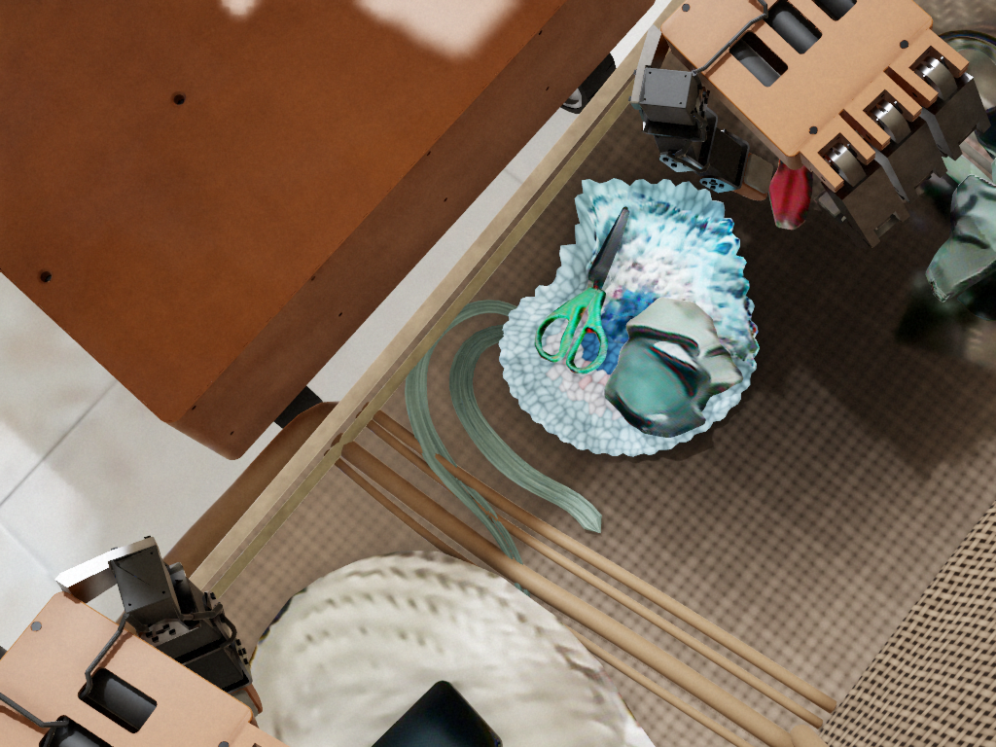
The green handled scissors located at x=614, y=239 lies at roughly 95 cm from the camera.
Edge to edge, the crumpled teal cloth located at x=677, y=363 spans 10 cm.
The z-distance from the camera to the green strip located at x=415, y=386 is 94 cm.
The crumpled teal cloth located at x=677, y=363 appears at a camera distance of 91 cm.
